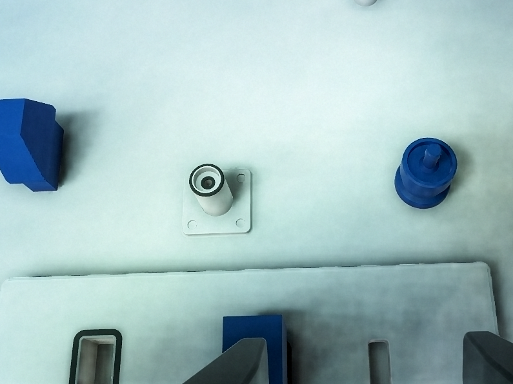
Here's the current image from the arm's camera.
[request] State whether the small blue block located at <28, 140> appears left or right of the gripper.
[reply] left
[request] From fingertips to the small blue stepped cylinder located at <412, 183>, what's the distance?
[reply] 5.6cm
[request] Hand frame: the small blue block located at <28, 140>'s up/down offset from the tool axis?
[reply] up: 3.0cm
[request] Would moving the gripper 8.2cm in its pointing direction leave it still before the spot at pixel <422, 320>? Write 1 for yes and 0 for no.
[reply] 0
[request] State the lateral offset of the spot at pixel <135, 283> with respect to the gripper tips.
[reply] left: 5.1cm
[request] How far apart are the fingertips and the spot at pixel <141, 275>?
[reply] 6.6cm
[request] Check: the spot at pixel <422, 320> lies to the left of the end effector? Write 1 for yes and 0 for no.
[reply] 0
